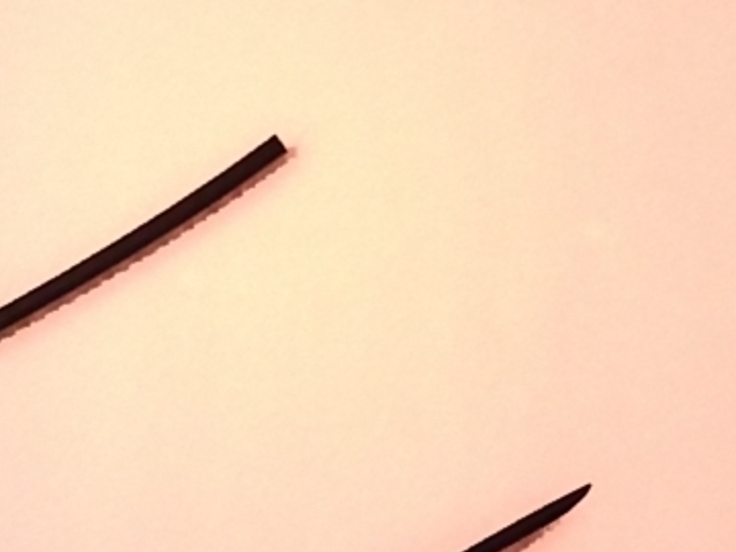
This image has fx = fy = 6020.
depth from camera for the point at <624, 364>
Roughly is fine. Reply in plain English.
Measured from the camera, the point at <624, 364> is 1.3 meters away.
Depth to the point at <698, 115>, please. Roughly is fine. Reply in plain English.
The camera's distance to the point at <698, 115> comes out to 1.3 meters.
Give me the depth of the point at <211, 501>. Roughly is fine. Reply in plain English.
Judging by eye, the point at <211, 501> is 1.3 meters from the camera.
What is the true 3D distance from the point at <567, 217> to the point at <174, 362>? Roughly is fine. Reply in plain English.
A straight line from the point at <567, 217> to the point at <174, 362> would be 0.1 meters long.
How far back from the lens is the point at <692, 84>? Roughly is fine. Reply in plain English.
Relative to the camera, the point at <692, 84> sits at a depth of 1.3 meters.
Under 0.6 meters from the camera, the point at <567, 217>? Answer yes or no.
No.
